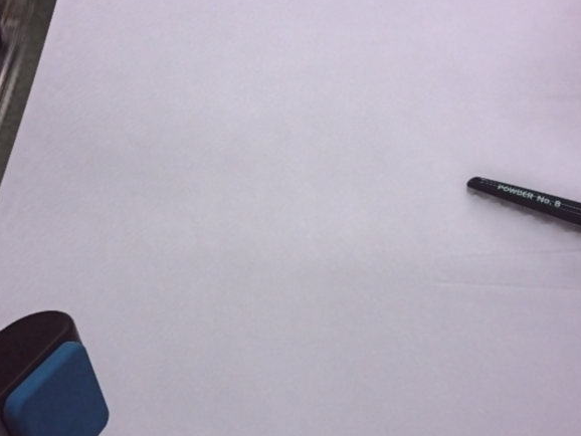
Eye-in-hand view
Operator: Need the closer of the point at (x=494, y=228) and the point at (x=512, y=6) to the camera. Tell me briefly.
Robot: Should be the point at (x=494, y=228).
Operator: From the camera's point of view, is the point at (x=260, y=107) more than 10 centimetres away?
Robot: Yes
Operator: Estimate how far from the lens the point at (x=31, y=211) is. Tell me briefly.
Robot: Its depth is about 25.5 centimetres.
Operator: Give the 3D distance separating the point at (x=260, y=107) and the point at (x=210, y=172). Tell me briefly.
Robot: Somewhere around 4.4 centimetres.
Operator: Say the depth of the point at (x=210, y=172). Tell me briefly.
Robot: Estimated at 25.4 centimetres.
